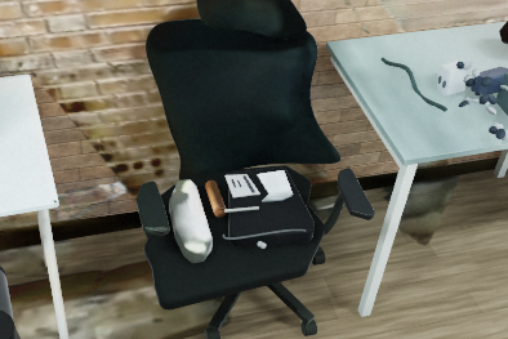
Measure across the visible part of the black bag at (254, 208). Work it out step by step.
Real size ≈ 25.4 cm
Edge pixels: (226, 212), (305, 203)
Size in pixels = sqrt((305 - 226)^2 + (212 - 203)^2) = 80 px
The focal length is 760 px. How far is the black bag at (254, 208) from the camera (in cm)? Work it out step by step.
Distance from the camera = focal length * real size / size in pixels = 760 * 25.4 / 80 = 241.3 cm
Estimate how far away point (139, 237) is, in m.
2.97
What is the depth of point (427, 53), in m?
2.60
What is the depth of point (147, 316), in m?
2.71
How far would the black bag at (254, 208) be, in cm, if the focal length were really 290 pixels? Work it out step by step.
Distance from the camera = focal length * real size / size in pixels = 290 * 25.4 / 80 = 92.1 cm
